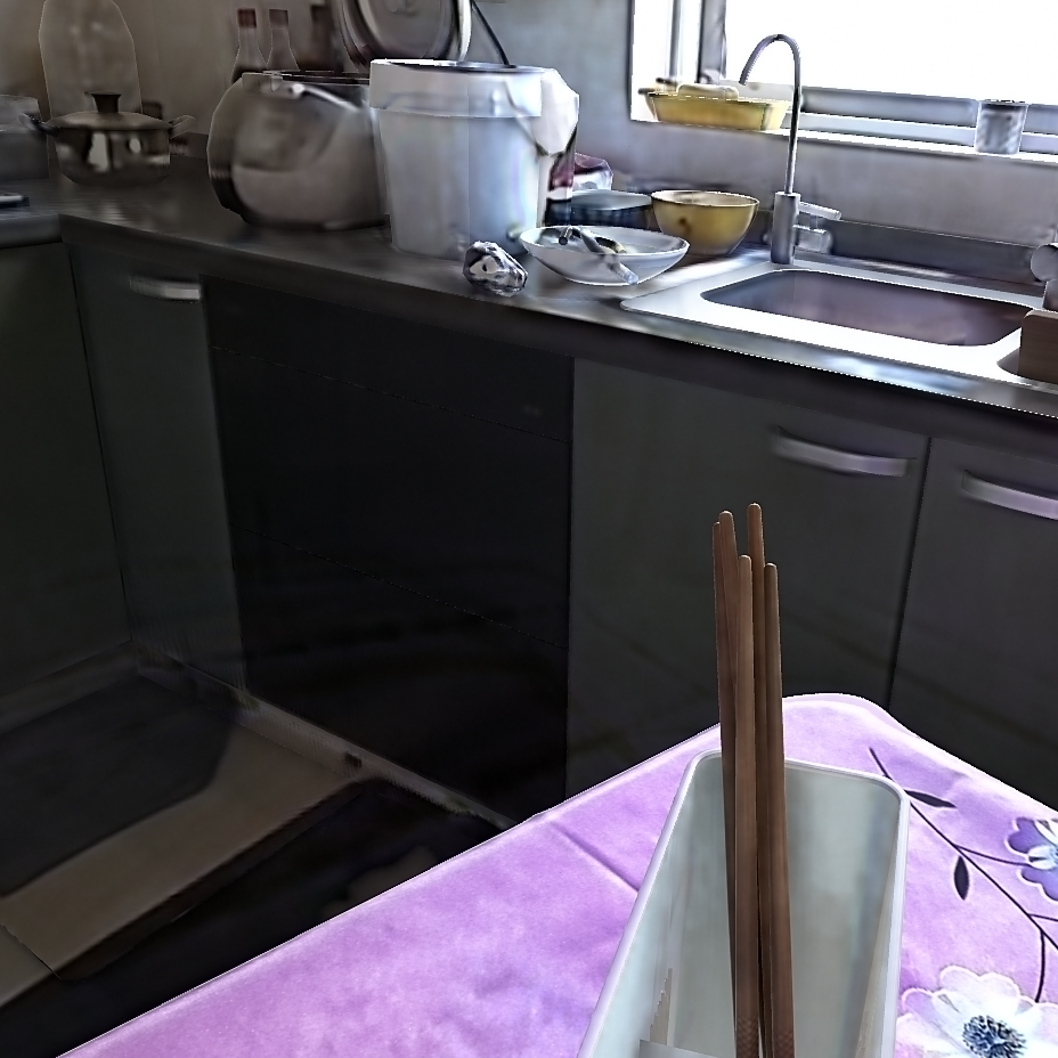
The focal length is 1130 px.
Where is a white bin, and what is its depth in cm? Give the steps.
Pixel: (487, 186)
Opposite edges: (383, 158), (574, 165)
Size in pixels = √((574 − 383)² + (165 − 158)²) = 191 px
True size ≈ 24.8 cm
Depth = focal length × true size ÷ size in pixels = 1130 × 24.8 ÷ 191 = 146.7 cm
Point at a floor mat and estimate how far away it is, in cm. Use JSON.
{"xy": [67, 855], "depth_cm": 160.3}
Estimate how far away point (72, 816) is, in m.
1.679
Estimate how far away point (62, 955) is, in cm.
143.4
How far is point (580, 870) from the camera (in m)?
0.538
